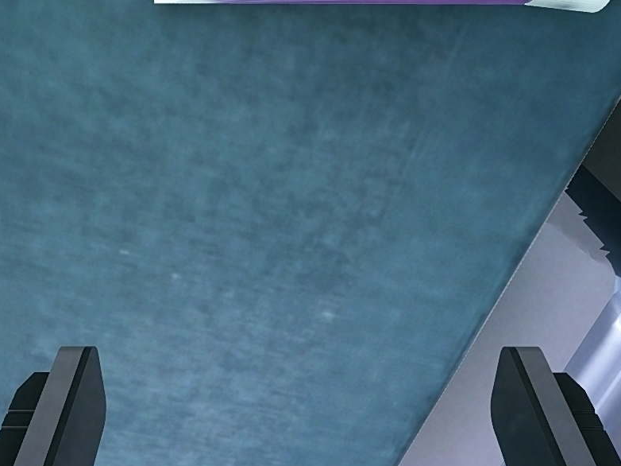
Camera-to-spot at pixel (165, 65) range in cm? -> Looks like 27.7 centimeters.
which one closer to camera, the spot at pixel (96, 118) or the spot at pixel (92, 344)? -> It's the spot at pixel (96, 118).
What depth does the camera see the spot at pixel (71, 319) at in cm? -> About 33.4 centimeters from the camera.
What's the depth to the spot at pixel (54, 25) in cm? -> 26.5 centimeters from the camera.
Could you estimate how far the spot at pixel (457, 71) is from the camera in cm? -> Roughly 29.1 centimeters from the viewpoint.
